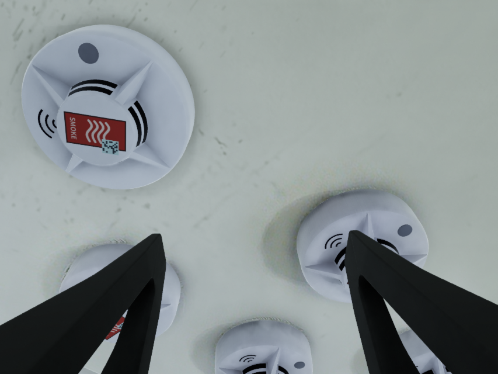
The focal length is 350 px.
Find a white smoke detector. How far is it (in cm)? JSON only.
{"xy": [93, 120], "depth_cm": 18.5}
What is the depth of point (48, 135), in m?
0.205
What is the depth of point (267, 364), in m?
0.323
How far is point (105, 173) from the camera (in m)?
0.219
